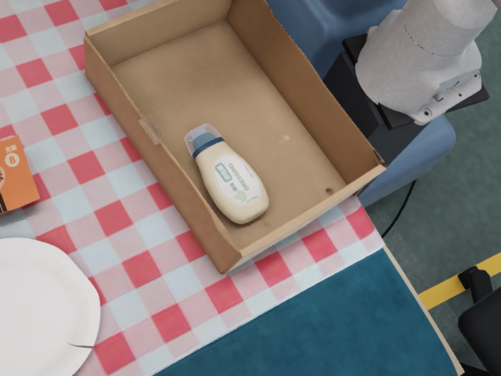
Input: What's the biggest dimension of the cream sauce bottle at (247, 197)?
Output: 11.7cm end to end.
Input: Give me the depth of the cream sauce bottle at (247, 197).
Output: I'd estimate 100.9cm.
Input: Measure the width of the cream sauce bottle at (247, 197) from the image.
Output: Approximately 7.0cm.
